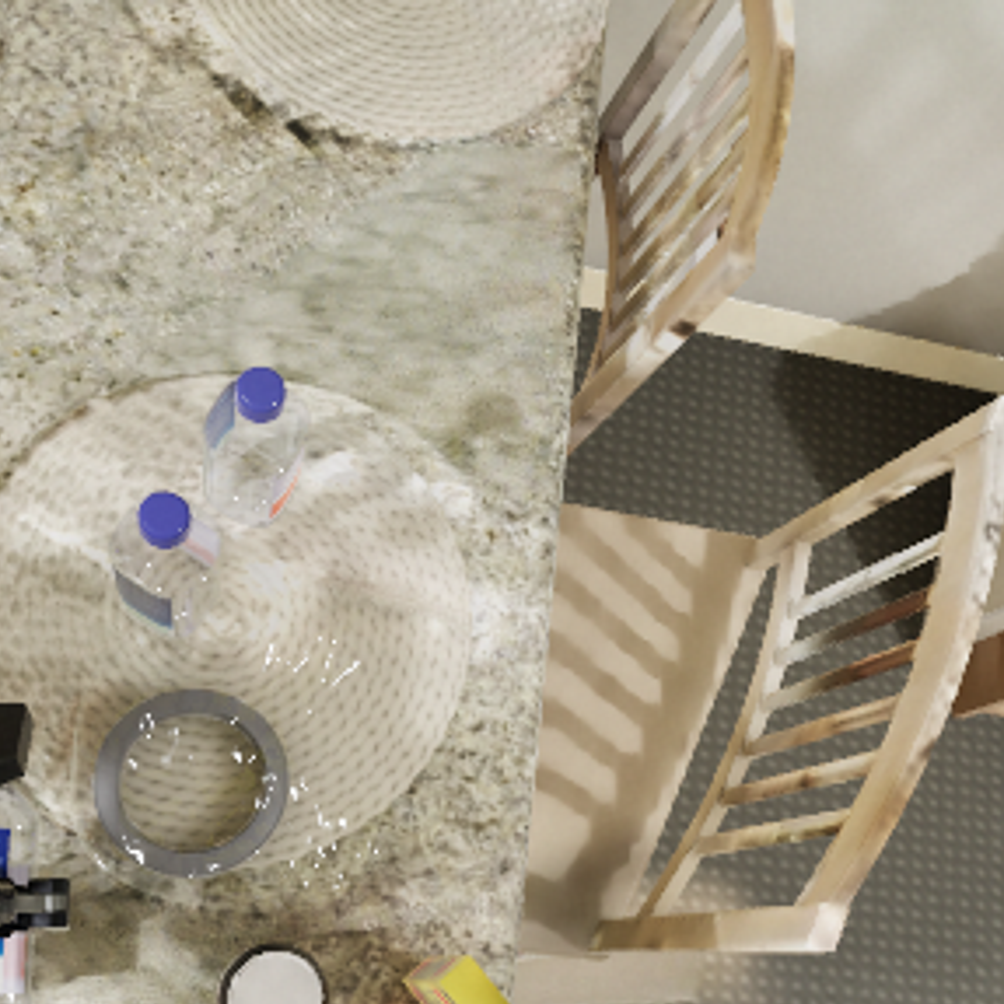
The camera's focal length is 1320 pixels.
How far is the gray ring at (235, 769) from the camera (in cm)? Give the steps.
True size ~ 19.8 cm
Edges: (70, 794), (363, 750)
Size in the image = sqrt((363 - 70)**2 + (794 - 750)**2) = 296 px
Depth = focal length * true size / size in the image = 1320 * 19.8 / 296 = 88.3 cm
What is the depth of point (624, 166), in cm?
133.6
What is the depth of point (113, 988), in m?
0.873
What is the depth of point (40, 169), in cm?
100.4
